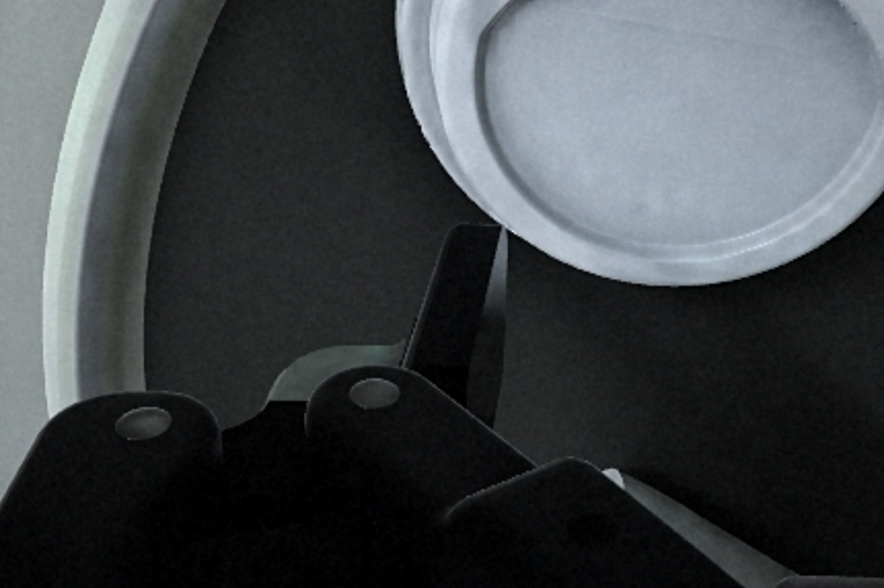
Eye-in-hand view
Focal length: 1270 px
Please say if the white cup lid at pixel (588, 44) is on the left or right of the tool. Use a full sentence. Compared with the jaws, the white cup lid at pixel (588, 44) is off to the left.
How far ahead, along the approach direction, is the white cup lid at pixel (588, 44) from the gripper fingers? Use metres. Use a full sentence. The axial distance from the jaws to the white cup lid at pixel (588, 44) is 0.030 metres.
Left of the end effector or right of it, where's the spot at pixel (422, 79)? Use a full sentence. To line up with the spot at pixel (422, 79), the gripper must shift left.
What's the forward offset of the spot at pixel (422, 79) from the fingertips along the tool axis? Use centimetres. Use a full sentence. The along-axis distance from the fingertips to the spot at pixel (422, 79) works out to 4.1 centimetres.
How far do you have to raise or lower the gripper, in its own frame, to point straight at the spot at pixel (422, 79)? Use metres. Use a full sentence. The TCP, moving up or down in gripper coordinates to center on the spot at pixel (422, 79), needs to go 0.013 metres up.
